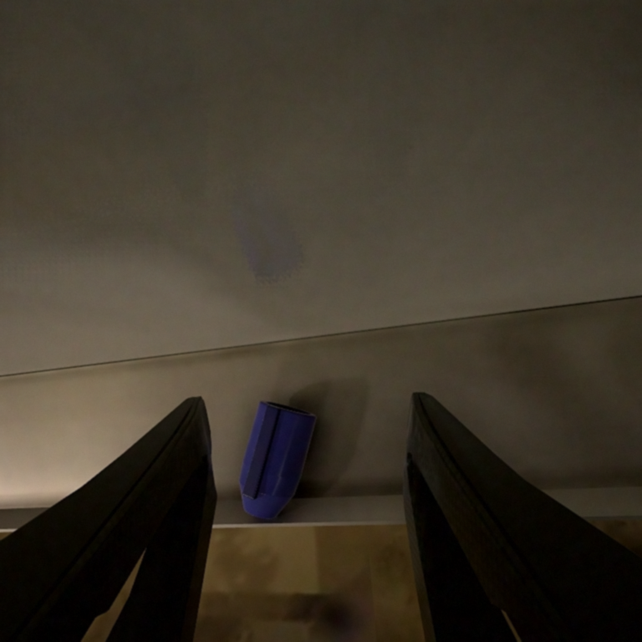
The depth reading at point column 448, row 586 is 79 millimeters.
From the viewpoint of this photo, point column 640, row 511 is 119 millimeters away.
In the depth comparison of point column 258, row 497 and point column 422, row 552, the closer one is point column 422, row 552.
